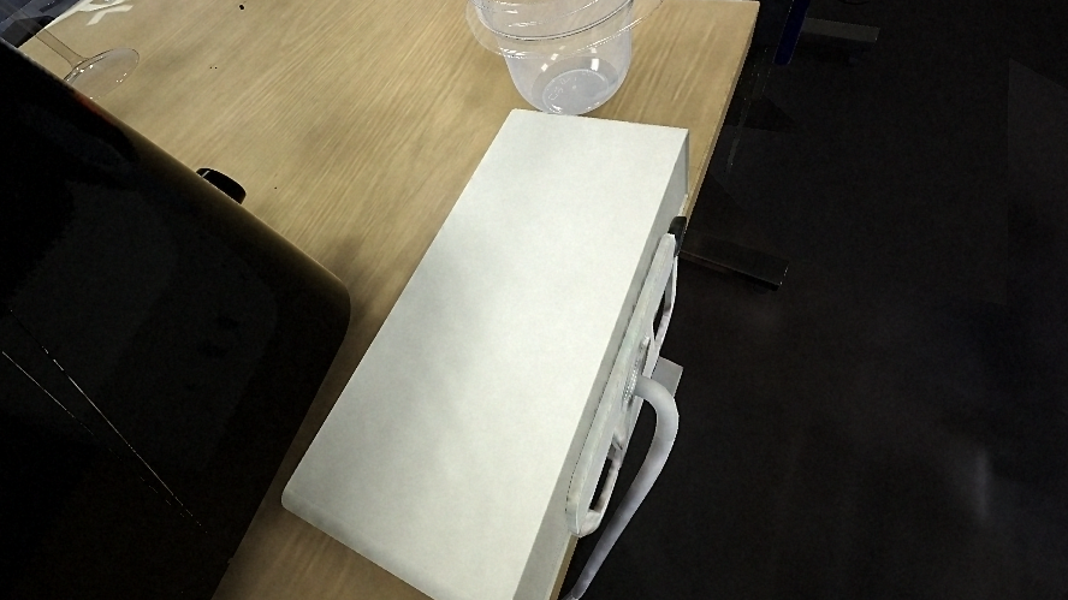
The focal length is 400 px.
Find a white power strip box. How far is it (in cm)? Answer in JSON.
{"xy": [481, 396], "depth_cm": 11.6}
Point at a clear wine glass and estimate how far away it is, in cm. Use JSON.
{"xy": [100, 70], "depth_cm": 35.4}
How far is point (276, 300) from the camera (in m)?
0.151
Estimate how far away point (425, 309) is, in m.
0.133
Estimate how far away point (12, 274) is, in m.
0.090
